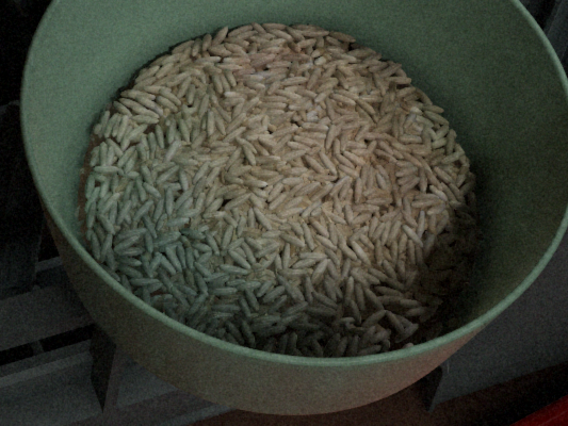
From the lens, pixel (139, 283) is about 20 inches away.
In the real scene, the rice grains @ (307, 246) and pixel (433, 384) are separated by 6 inches, point to point.
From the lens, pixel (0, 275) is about 24 inches away.
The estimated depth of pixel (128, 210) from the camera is 20 inches.
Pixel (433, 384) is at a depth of 26 inches.
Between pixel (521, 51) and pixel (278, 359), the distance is 4 inches.
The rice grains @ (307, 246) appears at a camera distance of 20 inches.
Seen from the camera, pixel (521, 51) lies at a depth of 20 inches.
